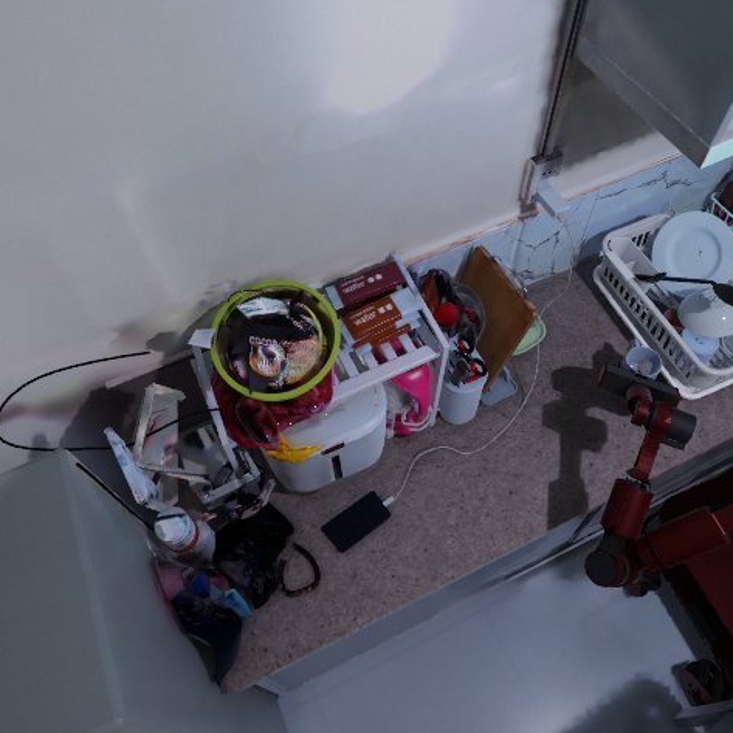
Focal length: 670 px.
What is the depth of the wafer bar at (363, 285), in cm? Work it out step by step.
True span ≈ 17.2 cm
Edges: (330, 299), (406, 269)
Span in the image = √((406 - 330)² + (299 - 269)²) = 82 px
Depth = focal length · true span / span in the image = 670 · 17.2 / 82 = 140.5 cm
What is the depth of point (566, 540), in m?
2.17
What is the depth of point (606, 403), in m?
1.61
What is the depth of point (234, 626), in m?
1.26
